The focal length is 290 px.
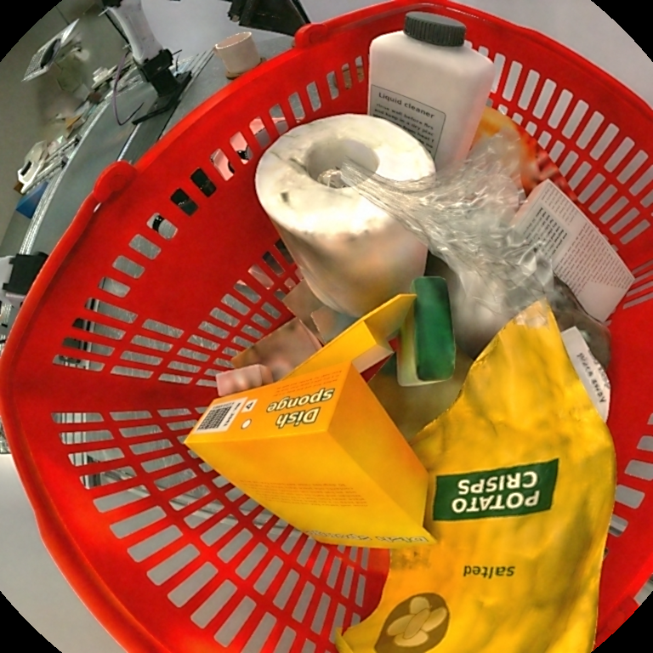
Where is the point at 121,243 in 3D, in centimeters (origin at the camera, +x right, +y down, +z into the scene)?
(-10.9, -4.4, 12.3)

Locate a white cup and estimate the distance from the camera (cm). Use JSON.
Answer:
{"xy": [242, 54], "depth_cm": 43.0}

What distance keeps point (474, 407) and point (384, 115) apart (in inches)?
7.46

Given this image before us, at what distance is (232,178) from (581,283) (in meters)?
0.278

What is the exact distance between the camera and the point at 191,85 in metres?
0.529

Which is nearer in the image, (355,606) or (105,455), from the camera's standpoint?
(355,606)

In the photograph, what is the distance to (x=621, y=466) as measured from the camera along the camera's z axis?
0.082 m

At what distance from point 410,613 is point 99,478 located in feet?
1.676

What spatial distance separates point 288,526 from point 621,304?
0.344m

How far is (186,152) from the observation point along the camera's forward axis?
0.392ft

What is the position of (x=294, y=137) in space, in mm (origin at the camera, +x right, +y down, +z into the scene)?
(-19, -115, 150)

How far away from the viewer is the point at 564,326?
0.515 feet

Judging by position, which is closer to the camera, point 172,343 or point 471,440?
point 471,440

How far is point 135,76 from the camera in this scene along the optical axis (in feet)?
2.272

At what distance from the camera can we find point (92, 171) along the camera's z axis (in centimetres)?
50.7

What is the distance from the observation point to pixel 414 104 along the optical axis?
13.2 cm

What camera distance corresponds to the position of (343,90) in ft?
0.518

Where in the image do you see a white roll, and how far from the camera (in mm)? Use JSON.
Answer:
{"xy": [309, 184], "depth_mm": 137}

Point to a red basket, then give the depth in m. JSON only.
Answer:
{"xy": [105, 235], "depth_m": 0.112}

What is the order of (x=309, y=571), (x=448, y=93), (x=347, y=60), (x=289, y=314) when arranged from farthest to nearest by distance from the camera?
(x=289, y=314) > (x=309, y=571) > (x=347, y=60) > (x=448, y=93)
